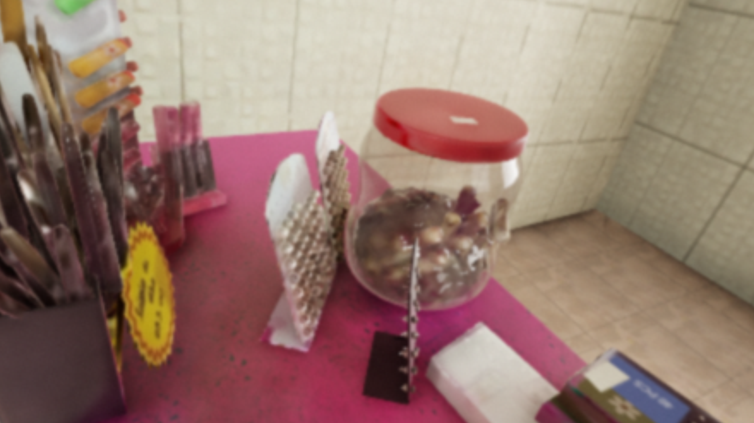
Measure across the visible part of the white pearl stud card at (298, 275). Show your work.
True size ≈ 14.5 cm
Edges: (296, 349), (303, 156)
Size in the image = sqrt((303 - 296)^2 + (349 - 156)^2) = 193 px
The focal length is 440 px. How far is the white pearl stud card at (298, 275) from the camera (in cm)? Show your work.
Depth = focal length * true size / size in the image = 440 * 14.5 / 193 = 33.1 cm
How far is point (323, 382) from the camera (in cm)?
30.1
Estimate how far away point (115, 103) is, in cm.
39.4
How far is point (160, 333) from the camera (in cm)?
26.5
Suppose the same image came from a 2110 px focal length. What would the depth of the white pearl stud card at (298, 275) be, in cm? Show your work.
Depth = focal length * true size / size in the image = 2110 * 14.5 / 193 = 158.5 cm
